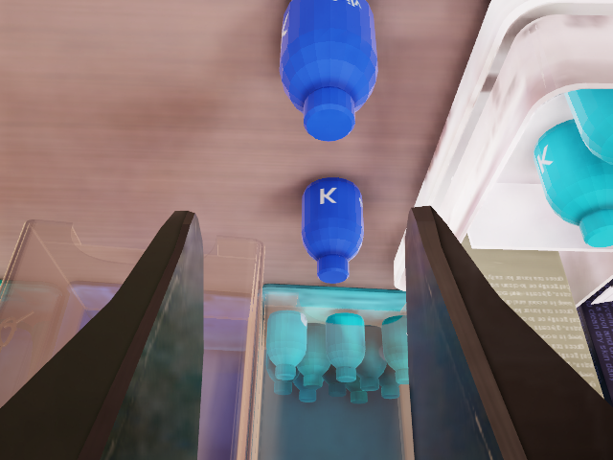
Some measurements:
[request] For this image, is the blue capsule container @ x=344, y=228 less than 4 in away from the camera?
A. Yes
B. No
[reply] B
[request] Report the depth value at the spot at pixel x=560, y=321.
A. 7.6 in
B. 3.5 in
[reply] A
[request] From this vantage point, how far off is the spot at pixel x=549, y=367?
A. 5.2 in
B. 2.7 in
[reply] B
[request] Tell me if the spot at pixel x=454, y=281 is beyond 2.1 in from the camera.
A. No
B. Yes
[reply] B
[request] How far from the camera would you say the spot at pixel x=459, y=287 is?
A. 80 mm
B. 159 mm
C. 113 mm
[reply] A
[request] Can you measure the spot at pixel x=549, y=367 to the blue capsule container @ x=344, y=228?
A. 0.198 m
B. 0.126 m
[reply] B
